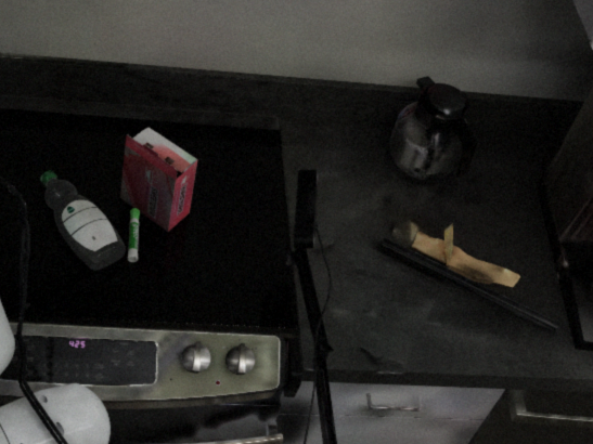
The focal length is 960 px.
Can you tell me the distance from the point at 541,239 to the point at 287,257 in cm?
56.6

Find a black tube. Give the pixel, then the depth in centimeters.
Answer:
(552, 327), 183.5 centimeters

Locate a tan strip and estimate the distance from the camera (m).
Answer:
(451, 261), 1.894 m

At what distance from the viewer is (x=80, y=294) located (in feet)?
5.584

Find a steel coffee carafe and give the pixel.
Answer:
(439, 122)

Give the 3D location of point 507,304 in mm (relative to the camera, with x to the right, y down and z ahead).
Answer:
(401, 157, 1849)

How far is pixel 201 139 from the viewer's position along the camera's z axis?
6.598 feet

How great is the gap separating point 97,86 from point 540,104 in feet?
3.162

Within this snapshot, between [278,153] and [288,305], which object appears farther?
[278,153]

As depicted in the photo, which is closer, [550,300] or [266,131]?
[550,300]

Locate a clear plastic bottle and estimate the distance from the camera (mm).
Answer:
(72,209), 1755 mm

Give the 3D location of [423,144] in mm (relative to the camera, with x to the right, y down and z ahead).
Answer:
(258, -158, 1979)

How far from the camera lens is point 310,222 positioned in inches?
64.46

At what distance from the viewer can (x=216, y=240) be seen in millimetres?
1841

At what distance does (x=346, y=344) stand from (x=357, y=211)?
0.328m

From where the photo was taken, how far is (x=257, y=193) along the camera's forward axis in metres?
1.941

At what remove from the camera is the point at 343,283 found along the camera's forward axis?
6.000 ft

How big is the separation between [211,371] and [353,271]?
35.1 centimetres

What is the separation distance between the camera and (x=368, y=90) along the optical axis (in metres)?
2.072

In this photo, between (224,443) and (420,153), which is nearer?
(224,443)

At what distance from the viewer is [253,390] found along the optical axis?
5.552 ft

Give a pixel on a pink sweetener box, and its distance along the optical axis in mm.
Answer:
[172,171], 1712 mm
